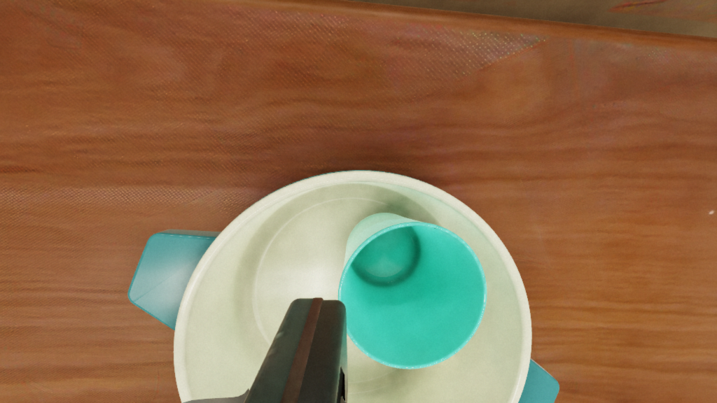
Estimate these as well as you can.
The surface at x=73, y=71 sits 14.7 centimeters from the camera.
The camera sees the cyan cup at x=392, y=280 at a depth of 16.2 centimeters.
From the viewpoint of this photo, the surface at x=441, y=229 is 9.7 centimeters away.
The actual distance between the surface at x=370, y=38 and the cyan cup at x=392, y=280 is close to 12.4 centimeters.
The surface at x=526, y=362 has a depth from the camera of 11.3 centimeters.
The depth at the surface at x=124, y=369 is 16.0 centimeters.
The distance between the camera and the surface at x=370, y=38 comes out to 15.7 centimeters.
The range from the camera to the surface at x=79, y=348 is 15.7 centimeters.
